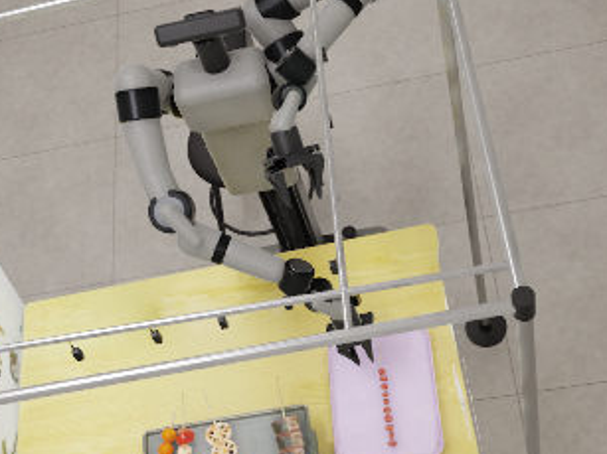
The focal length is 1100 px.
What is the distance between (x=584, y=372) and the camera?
10.142 feet

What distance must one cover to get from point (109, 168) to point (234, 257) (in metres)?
1.75

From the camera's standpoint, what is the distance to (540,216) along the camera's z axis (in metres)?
3.39

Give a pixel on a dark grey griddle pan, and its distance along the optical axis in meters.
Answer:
(248,435), 2.304 meters

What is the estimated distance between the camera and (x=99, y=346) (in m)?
2.57

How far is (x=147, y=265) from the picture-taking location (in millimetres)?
3583

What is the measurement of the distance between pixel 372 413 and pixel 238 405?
301mm

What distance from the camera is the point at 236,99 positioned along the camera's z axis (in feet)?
7.36

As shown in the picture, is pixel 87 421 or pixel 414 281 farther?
pixel 87 421

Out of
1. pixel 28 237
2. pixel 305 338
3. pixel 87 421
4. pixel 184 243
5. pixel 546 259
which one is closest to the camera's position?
pixel 305 338

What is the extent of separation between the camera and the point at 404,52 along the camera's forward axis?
12.632 feet

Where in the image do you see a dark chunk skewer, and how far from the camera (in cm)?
(291, 445), 225.5 cm

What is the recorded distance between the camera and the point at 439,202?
3489 mm

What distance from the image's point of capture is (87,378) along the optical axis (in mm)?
1560

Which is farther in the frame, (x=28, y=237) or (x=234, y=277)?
(x=28, y=237)

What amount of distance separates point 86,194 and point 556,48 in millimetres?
1660

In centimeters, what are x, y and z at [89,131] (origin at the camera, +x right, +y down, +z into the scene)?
(-76.6, -34.4, 395.0)

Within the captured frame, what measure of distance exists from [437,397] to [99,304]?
0.85 m

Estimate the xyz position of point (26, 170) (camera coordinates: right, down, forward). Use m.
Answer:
(-0.987, -0.201, 3.910)
